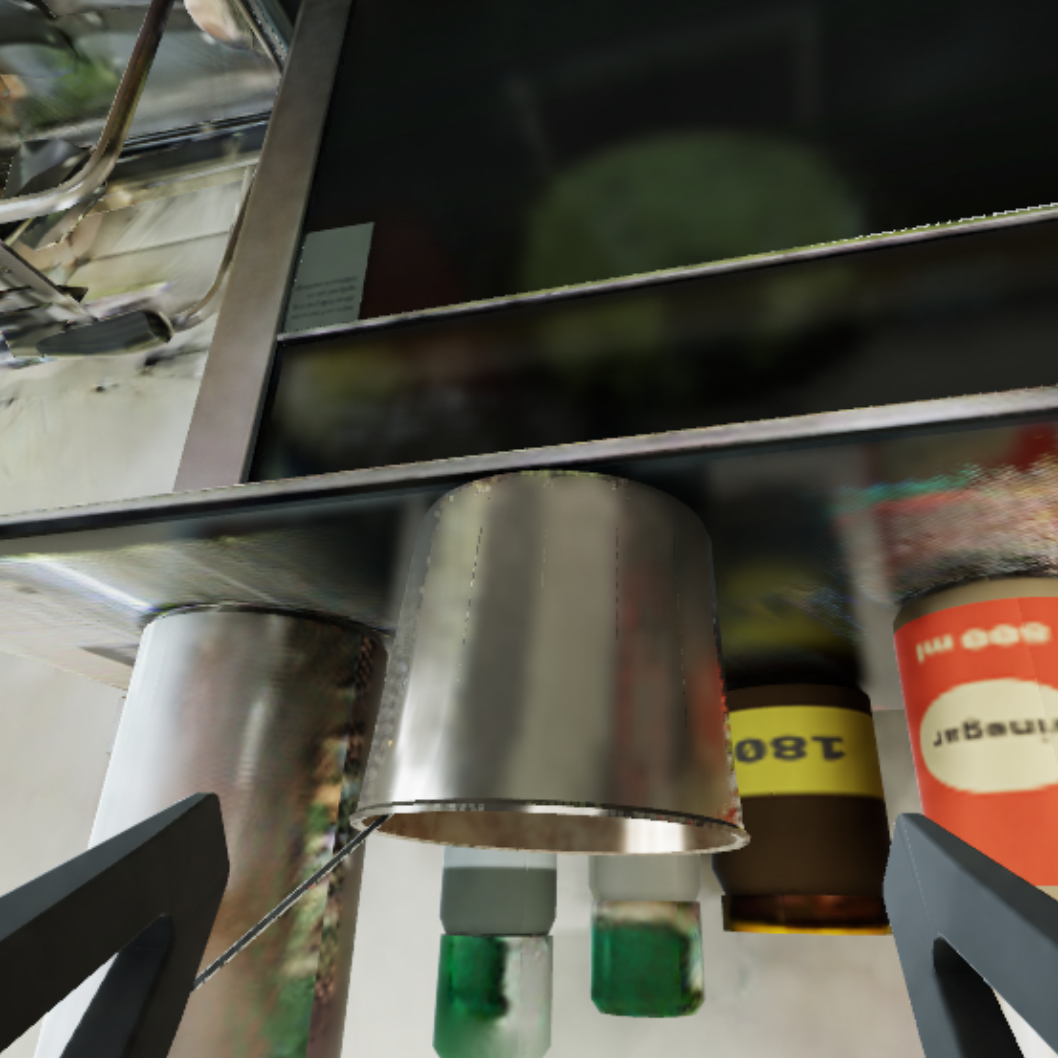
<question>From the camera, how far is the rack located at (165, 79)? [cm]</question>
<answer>Around 62.7 cm.</answer>
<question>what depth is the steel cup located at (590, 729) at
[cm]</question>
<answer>I'd estimate 13.6 cm.</answer>
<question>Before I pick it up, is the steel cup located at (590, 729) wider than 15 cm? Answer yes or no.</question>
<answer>No.</answer>
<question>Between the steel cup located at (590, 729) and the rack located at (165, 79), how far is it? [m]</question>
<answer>My estimate is 0.687 m.</answer>
